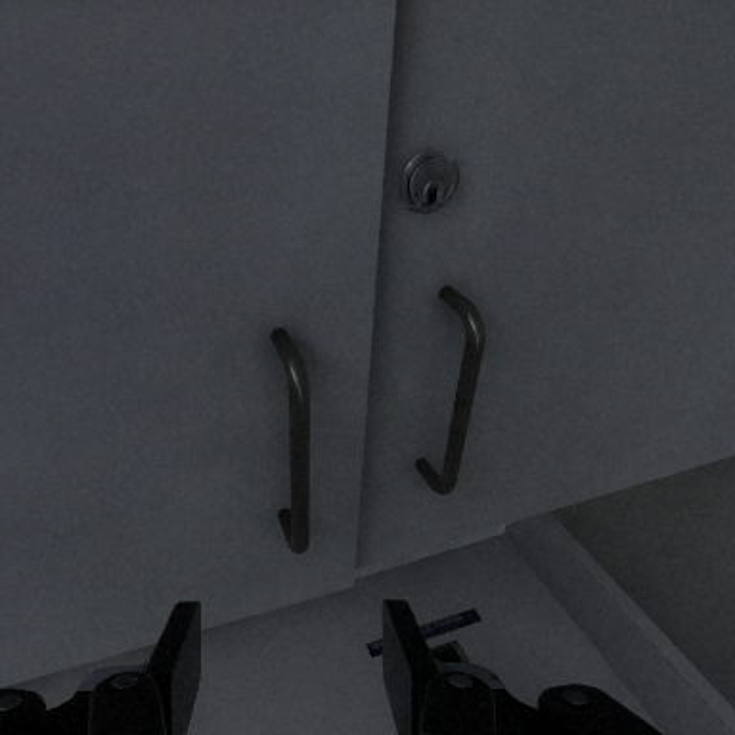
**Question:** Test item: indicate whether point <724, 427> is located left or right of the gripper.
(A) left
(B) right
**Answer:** B

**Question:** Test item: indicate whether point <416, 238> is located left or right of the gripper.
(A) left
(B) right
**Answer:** B

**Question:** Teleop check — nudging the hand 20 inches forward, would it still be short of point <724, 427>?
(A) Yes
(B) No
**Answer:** B

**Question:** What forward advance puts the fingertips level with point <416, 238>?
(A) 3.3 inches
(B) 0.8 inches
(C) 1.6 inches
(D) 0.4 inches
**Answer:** A

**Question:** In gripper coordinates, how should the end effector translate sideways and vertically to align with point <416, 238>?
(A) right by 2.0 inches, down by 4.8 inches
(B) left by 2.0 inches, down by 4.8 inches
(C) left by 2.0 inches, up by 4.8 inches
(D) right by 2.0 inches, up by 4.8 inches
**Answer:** D

